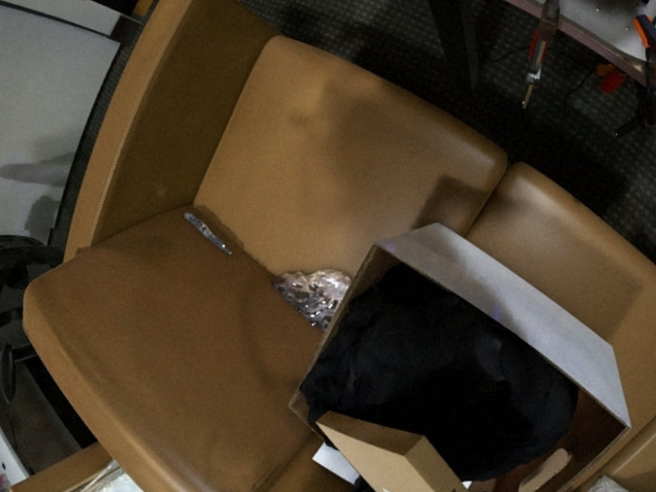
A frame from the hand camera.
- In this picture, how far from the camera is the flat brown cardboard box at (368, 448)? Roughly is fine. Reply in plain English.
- Along the camera's viewing axis, the flat brown cardboard box at (368, 448) is 34 centimetres out.
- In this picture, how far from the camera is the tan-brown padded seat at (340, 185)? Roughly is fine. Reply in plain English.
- Along the camera's viewing axis, the tan-brown padded seat at (340, 185) is 73 centimetres out.
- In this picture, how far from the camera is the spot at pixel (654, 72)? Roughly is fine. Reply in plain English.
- Along the camera's viewing axis, the spot at pixel (654, 72) is 29 centimetres out.
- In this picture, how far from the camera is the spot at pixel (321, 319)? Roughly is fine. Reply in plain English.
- Along the camera's viewing axis, the spot at pixel (321, 319) is 75 centimetres out.
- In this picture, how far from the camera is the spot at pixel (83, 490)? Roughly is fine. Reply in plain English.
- Along the camera's viewing axis, the spot at pixel (83, 490) is 59 centimetres out.
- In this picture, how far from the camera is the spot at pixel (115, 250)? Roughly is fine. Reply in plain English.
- Along the camera's viewing axis, the spot at pixel (115, 250) is 71 centimetres out.
